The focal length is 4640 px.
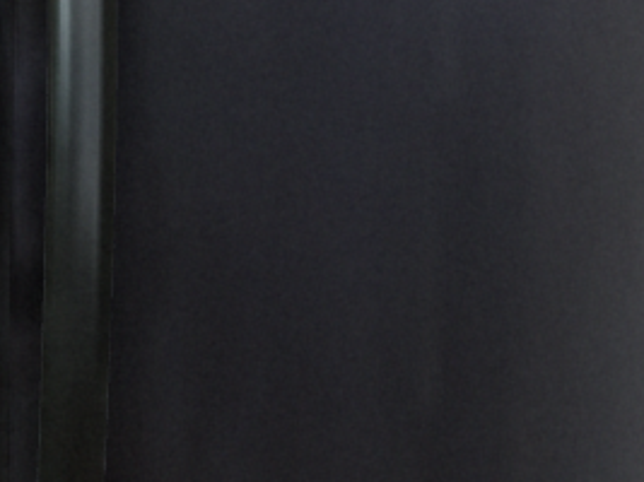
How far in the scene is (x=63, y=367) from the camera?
231.2 cm

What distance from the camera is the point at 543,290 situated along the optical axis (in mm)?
2389

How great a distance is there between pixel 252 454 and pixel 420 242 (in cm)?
15.0

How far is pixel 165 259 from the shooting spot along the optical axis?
234.4 centimetres

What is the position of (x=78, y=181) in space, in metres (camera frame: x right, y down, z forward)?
(-0.119, -0.029, 2.265)

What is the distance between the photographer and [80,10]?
2.232 metres

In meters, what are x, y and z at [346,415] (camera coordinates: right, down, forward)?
(0.012, 0.091, 2.408)

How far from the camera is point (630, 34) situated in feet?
7.606

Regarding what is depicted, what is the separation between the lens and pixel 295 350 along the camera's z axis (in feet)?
7.817

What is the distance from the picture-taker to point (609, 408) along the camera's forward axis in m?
2.438

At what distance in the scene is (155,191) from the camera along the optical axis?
232.3cm

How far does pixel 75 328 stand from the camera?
2301 millimetres

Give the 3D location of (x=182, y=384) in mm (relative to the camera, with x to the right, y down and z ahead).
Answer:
(-72, 74, 2385)

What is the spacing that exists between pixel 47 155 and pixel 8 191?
7.4cm
